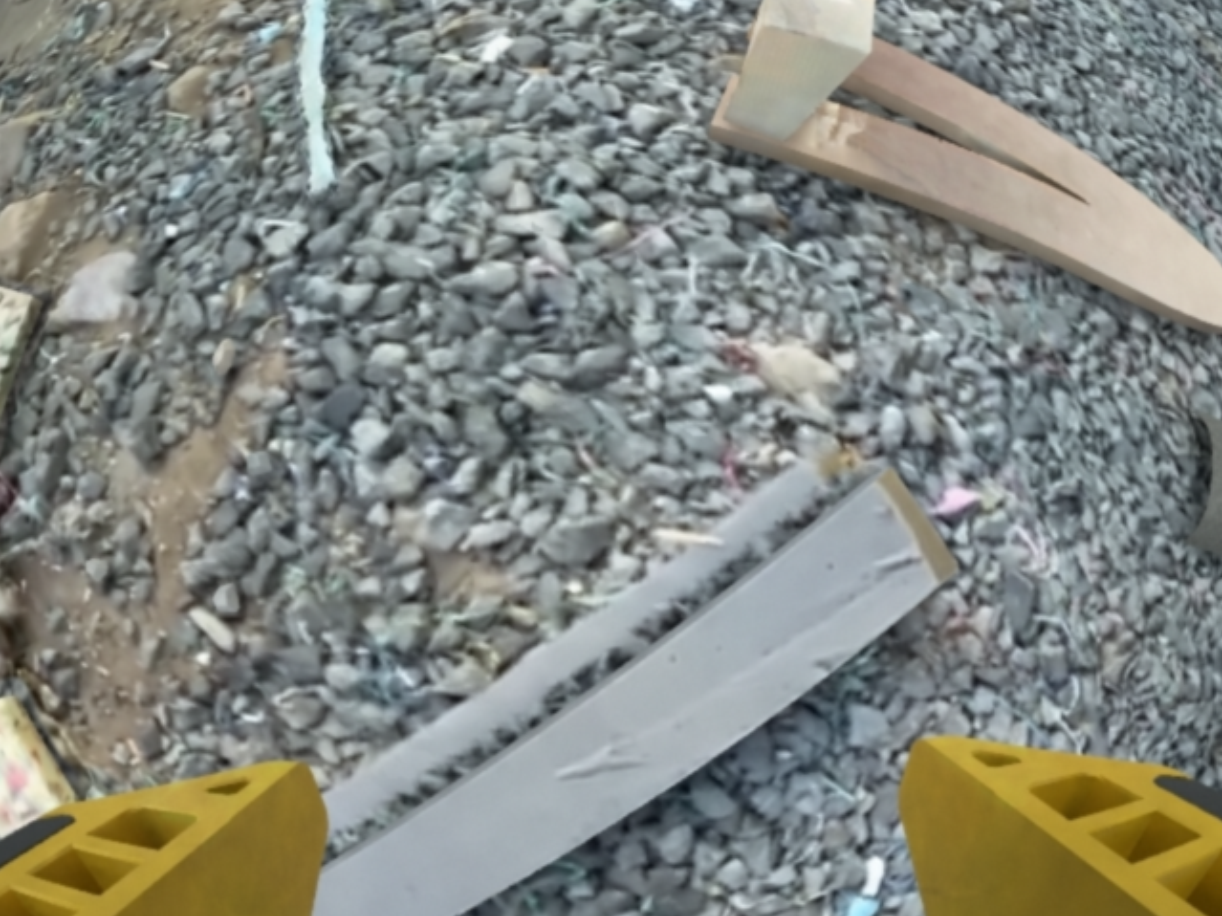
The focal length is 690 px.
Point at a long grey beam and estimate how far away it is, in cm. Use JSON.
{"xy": [785, 630], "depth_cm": 31.8}
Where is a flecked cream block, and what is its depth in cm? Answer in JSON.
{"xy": [35, 786], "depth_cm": 34.7}
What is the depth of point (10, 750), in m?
0.35
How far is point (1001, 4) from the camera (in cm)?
37.0
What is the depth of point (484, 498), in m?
0.37
